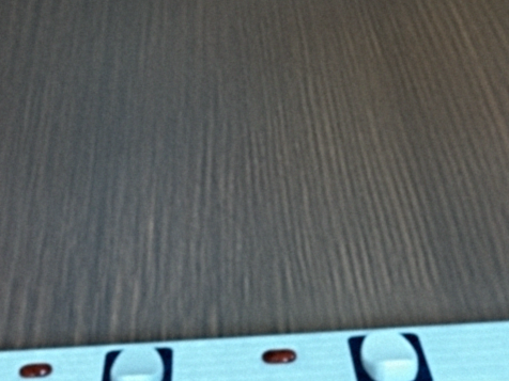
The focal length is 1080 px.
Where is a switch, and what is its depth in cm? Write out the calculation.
Location: (383, 365)
Opposite edges: (361, 358), (416, 358)
Size in pixels = 416 − 361 = 55 px
Real size ≈ 1.1 cm
Depth = focal length × real size / size in pixels = 1080 × 1.1 / 55 = 21.6 cm
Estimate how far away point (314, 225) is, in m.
0.290
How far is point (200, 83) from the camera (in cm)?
33.8
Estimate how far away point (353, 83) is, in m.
0.329
